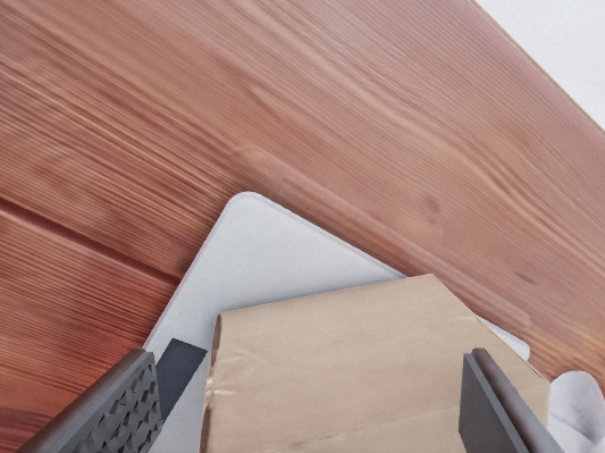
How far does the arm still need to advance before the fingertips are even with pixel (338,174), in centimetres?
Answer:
15.9
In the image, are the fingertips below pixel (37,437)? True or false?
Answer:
False.
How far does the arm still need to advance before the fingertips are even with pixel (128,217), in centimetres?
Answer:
13.2
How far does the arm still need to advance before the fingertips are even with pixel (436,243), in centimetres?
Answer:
18.0
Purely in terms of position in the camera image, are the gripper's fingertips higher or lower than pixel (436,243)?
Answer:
Lower.
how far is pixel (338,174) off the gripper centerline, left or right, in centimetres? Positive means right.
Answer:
0.5
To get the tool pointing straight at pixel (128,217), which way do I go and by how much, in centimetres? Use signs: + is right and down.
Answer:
-12.0, -2.4
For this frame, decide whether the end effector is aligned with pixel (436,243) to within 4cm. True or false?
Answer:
False.
